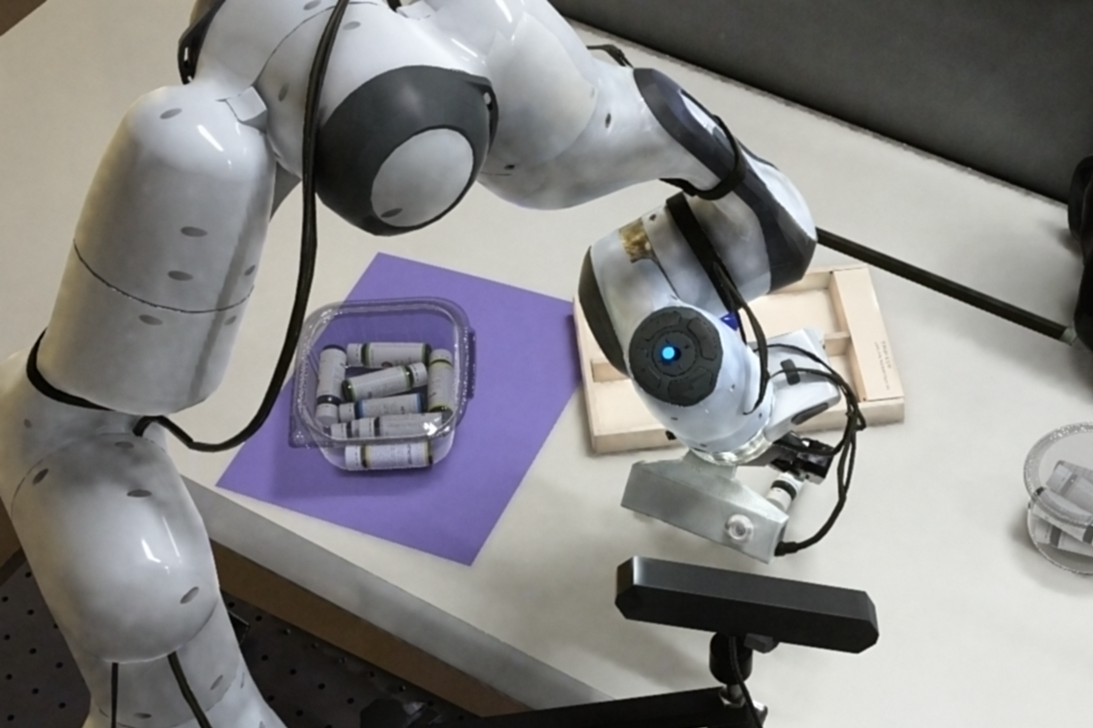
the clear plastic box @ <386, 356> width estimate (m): 0.17
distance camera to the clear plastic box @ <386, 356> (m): 1.88
